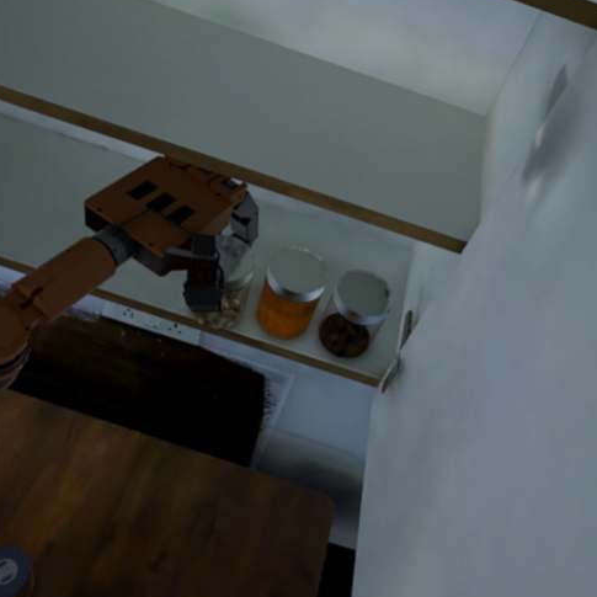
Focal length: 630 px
Can you tell me whether the point at column 209, row 200 or the silver lid jar near column 356, row 340 is closer to the camera? Tell me briefly. -> It looks like the point at column 209, row 200 is nearer.
Give me the range from the camera to the point at column 134, row 72. Tell me briefly. -> Depth: 0.748 meters.
Relative to the camera, is the point at column 335, row 154 nearer than the point at column 28, row 344? -> no
Tell which is farther away: the point at column 49, row 305 or the point at column 453, row 150. Tell me briefly. -> Looks like the point at column 453, row 150.
Depth of the point at column 181, row 64 from the viewer? Tell me briefly. -> Roughly 0.777 meters.
How far would I have to move to get from the point at column 209, row 200 to the silver lid jar near column 356, row 340 in a straight line? Tell me briefly. -> My estimate is 0.287 meters.
